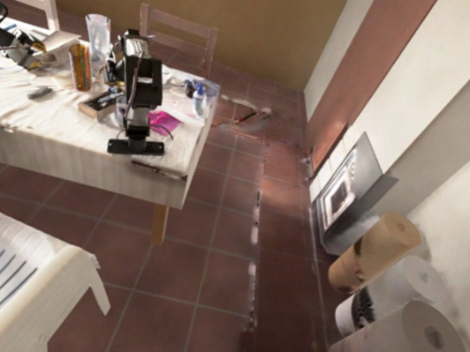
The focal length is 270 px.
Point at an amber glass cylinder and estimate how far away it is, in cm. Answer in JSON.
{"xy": [83, 69], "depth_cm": 111.7}
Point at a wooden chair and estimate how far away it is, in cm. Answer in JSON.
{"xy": [191, 26], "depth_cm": 167.9}
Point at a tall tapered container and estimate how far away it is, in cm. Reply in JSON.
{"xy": [103, 25], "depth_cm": 129.0}
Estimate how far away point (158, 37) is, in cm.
174.6
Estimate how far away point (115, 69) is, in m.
0.955
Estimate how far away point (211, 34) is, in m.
1.690
